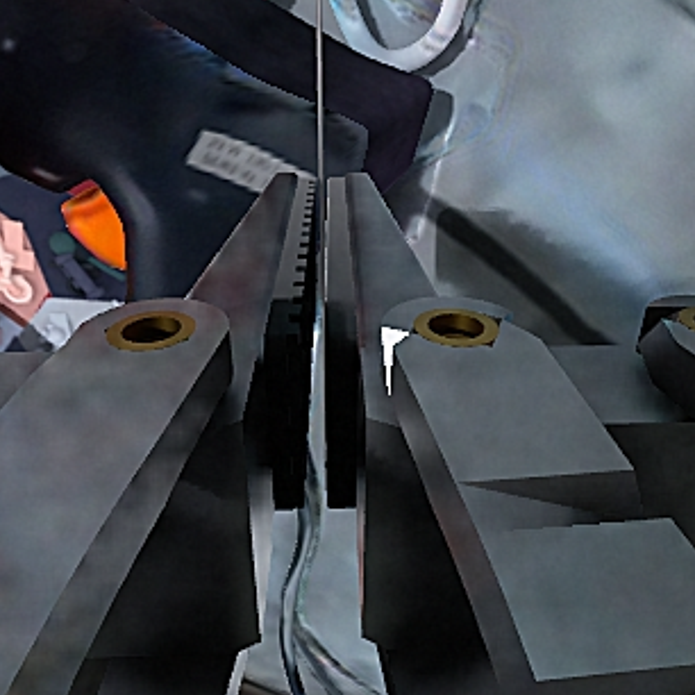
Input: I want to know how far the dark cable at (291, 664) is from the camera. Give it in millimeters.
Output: 255 mm
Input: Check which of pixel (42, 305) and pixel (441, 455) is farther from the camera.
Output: pixel (42, 305)
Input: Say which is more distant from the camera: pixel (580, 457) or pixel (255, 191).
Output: pixel (255, 191)
